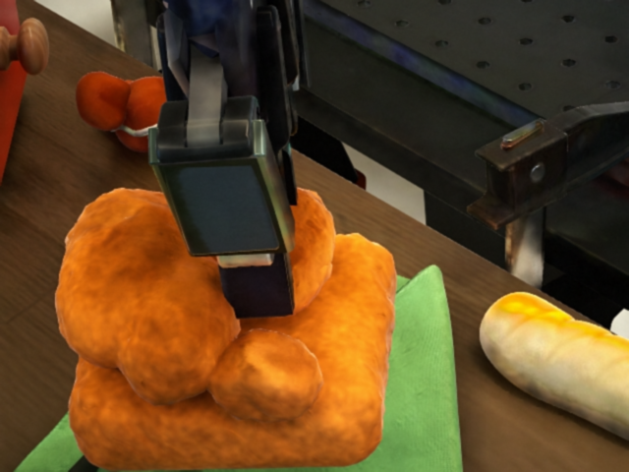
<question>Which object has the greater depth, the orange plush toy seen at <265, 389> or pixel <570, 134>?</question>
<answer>pixel <570, 134></answer>
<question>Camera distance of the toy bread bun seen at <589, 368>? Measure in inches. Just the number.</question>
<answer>31</answer>
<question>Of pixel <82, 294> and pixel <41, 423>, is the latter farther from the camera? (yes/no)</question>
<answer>Yes.</answer>
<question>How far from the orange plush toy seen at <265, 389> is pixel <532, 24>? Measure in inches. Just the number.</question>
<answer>13</answer>
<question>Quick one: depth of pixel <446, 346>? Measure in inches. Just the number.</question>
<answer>32</answer>
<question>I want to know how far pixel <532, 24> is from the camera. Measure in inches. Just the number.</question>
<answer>38</answer>
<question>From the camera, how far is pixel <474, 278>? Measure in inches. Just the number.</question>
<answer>34</answer>
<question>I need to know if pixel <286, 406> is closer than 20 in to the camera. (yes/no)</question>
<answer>No.</answer>
